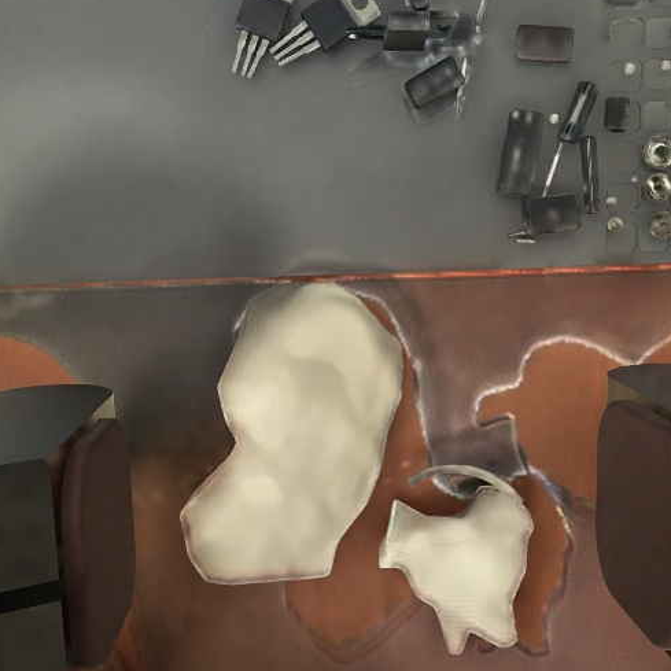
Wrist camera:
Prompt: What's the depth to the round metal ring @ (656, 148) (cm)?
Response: 22.6 cm

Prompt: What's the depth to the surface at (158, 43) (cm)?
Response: 22.1 cm

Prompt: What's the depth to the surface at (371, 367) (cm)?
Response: 22.2 cm

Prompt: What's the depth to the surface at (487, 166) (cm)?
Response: 22.8 cm

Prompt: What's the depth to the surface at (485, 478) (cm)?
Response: 22.6 cm

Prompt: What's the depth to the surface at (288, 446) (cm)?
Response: 21.6 cm

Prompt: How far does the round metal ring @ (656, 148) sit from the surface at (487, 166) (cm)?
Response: 3.8 cm

